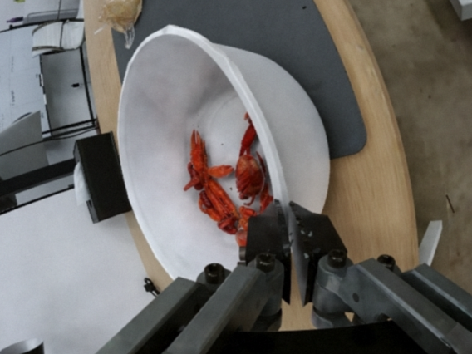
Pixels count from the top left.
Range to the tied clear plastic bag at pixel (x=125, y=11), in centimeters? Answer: It's roughly 29.5 centimetres from the lens.
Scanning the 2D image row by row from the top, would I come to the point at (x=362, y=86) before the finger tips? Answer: Yes.
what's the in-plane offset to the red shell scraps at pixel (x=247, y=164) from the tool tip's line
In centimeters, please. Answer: Just 2.1 centimetres left and 0.0 centimetres up.
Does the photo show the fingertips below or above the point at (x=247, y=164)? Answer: In the photo, the fingertips are below the point at (x=247, y=164).
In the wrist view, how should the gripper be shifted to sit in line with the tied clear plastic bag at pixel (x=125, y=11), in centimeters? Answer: I'd say 22.9 centimetres left and 23.2 centimetres up.
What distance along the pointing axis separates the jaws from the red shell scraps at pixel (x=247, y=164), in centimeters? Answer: Approx. 9.0 centimetres.
